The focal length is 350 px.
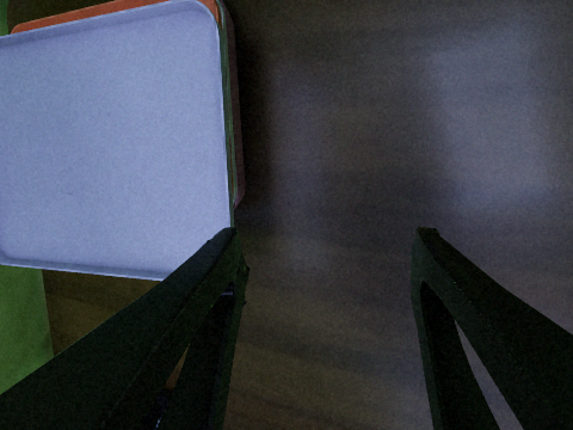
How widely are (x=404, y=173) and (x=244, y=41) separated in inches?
8.46

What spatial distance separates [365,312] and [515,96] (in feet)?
0.811

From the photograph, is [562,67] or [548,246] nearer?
[562,67]

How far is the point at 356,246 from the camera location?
1.179ft

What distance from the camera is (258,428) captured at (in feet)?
1.520

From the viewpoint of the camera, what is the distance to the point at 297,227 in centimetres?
38.5

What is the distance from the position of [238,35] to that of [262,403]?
0.434 metres

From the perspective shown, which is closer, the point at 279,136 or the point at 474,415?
the point at 474,415

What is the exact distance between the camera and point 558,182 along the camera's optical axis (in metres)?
0.271

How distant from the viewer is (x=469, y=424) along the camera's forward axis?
2.77 inches

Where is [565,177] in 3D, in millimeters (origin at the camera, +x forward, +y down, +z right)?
(268, -31, 231)

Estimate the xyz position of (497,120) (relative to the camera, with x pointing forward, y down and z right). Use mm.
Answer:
(283, -81, 181)

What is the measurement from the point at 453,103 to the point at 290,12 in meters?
0.180

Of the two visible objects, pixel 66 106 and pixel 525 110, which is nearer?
pixel 525 110

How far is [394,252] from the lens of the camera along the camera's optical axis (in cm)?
34.3

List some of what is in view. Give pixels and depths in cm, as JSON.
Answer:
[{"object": "pink tray", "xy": [233, 87], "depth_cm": 35.6}, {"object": "lavender tray", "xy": [87, 108], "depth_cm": 33.9}]

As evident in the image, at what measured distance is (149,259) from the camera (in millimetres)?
334

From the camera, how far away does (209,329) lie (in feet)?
0.281
